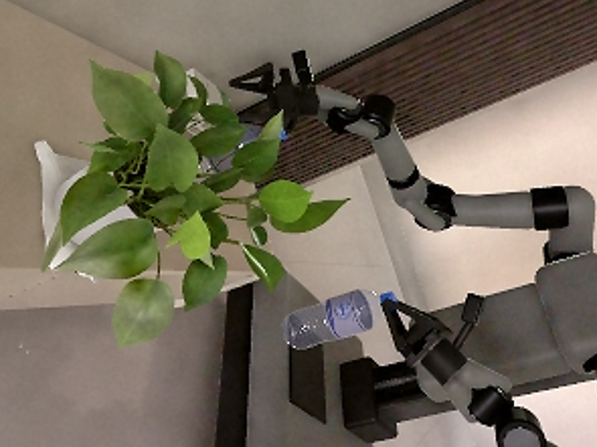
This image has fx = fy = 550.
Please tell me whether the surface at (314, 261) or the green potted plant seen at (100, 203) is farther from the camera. The surface at (314, 261)
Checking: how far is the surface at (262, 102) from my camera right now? Roughly 43.3 inches
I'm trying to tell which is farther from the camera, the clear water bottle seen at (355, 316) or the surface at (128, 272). The clear water bottle seen at (355, 316)
